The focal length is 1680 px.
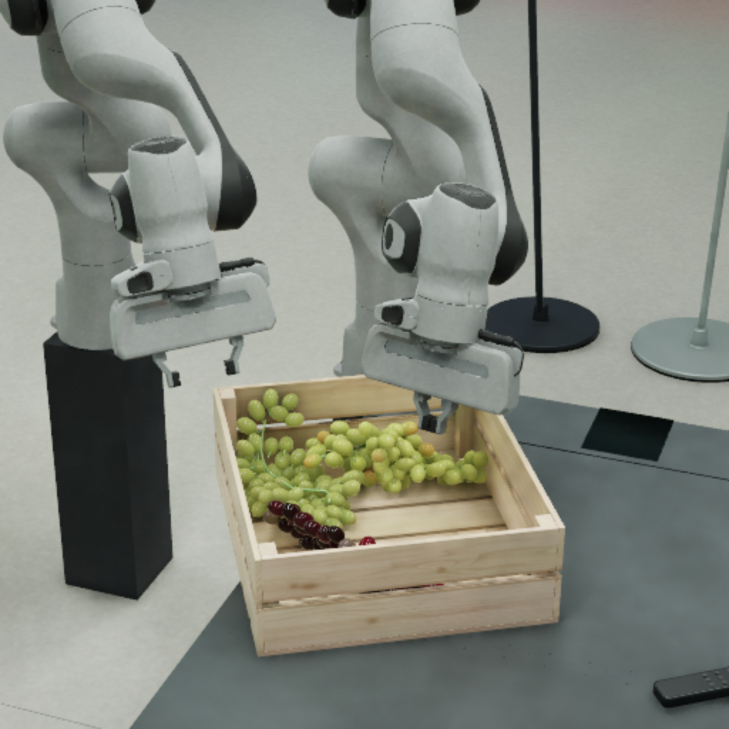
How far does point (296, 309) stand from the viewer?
3919 millimetres

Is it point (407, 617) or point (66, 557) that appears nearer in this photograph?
point (407, 617)

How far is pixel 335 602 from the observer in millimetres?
1952

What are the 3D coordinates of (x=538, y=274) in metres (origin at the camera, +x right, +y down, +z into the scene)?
(0.389, -0.202, 3.740)

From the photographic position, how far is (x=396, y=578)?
6.409 feet

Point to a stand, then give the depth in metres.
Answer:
(698, 338), 3.699 metres

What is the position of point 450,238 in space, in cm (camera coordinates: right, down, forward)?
(10.0, -14.6, 193.6)

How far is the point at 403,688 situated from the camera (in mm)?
1917

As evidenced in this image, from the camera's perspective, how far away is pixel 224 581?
2.931 m

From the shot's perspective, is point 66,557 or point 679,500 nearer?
point 679,500

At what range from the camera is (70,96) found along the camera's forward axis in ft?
8.087

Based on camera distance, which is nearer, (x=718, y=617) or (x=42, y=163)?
(x=718, y=617)

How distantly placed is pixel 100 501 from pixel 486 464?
815 mm

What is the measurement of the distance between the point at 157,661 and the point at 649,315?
5.426 feet

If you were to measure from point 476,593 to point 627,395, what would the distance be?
1635mm

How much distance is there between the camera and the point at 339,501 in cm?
219.6

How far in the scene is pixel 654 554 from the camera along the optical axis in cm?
216.4

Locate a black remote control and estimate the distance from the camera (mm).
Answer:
[696, 689], 1893 mm

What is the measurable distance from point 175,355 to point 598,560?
173.5cm
